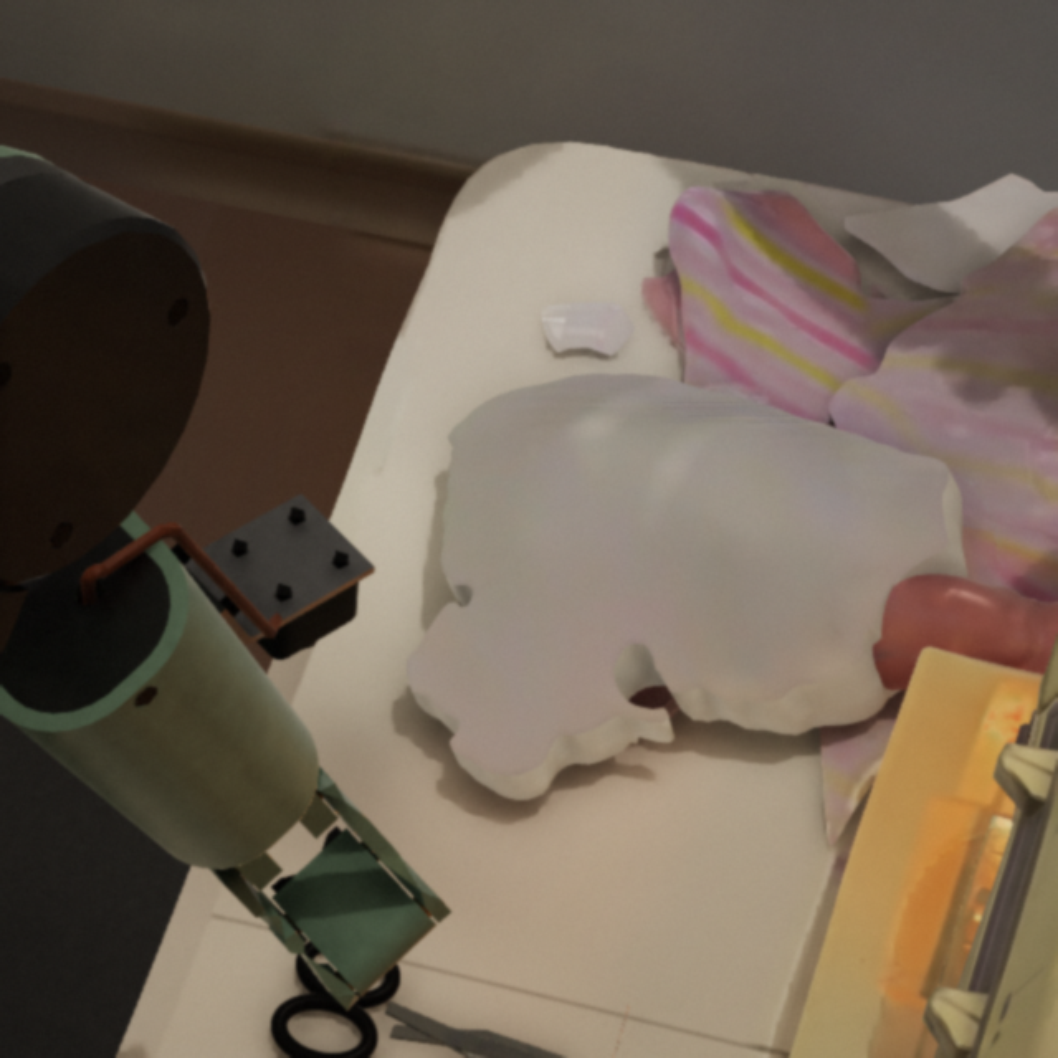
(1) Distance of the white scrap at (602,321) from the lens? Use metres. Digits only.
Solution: 1.022
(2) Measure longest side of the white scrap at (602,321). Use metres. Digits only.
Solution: 0.033
